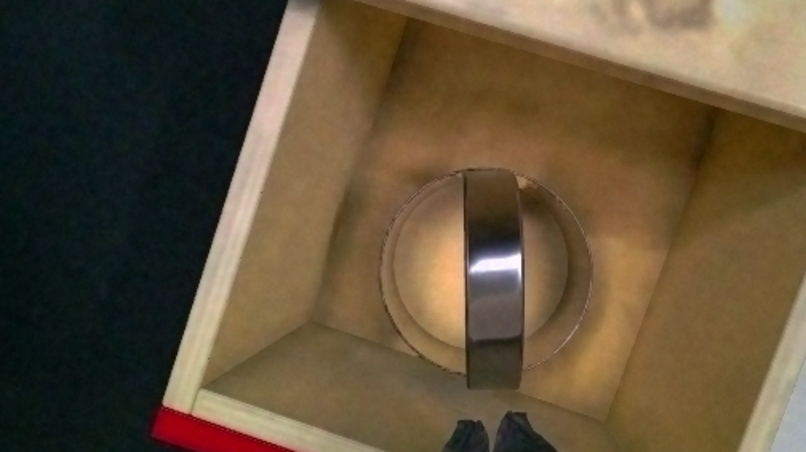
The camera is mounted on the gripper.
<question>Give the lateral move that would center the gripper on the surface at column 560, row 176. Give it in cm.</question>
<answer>2.5 cm to the right.</answer>
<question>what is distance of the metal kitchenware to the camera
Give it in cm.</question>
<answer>12.6 cm.</answer>
